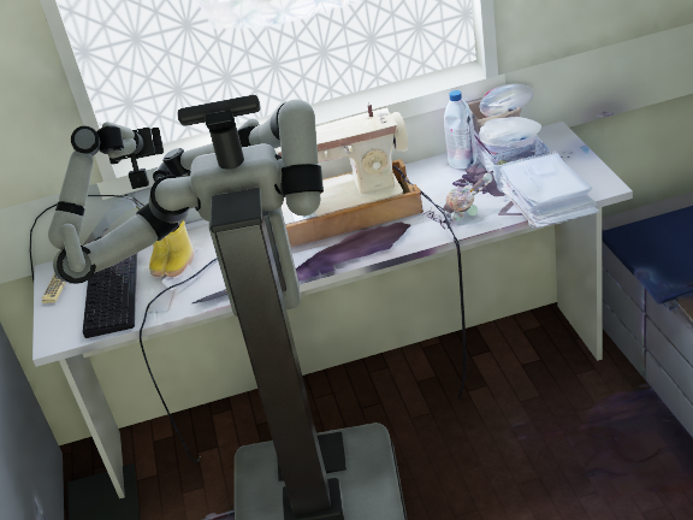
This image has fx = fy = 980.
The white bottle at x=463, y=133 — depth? 291 cm
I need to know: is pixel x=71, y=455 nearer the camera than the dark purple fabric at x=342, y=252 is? No
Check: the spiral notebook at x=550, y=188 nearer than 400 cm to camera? Yes
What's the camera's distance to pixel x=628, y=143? 324 cm
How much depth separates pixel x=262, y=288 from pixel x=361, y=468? 66 cm
